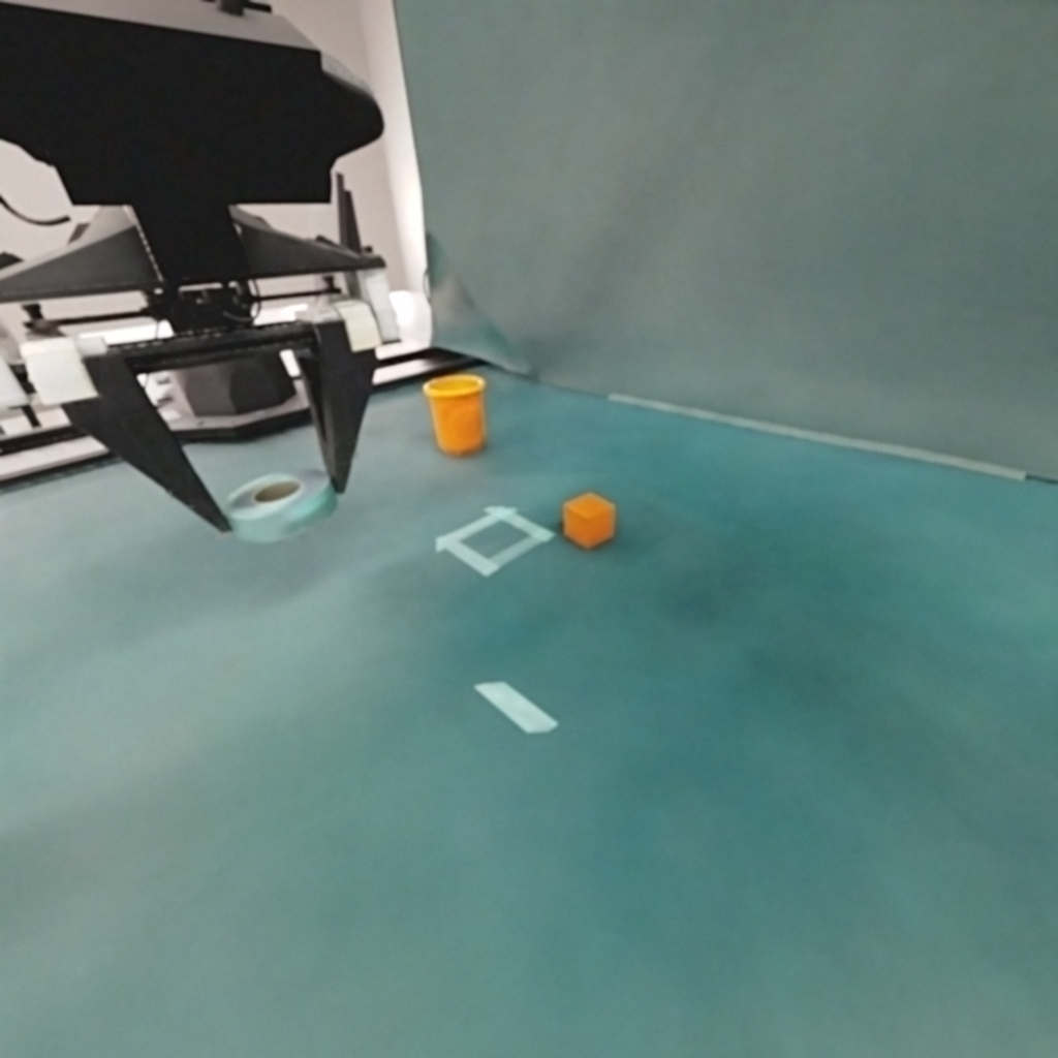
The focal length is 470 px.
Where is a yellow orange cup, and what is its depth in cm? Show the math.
Pixel: (467, 425)
Opposite edges: (455, 377), (455, 453)
Size in the image = 453 - 377 = 76 px
Physical size: about 8.0 cm
Depth = focal length * physical size / size in the image = 470 * 8.0 / 76 = 49.5 cm
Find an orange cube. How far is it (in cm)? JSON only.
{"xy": [586, 521], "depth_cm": 31.1}
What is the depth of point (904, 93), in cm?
37.1
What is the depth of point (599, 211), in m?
0.58
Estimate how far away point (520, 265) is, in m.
0.69
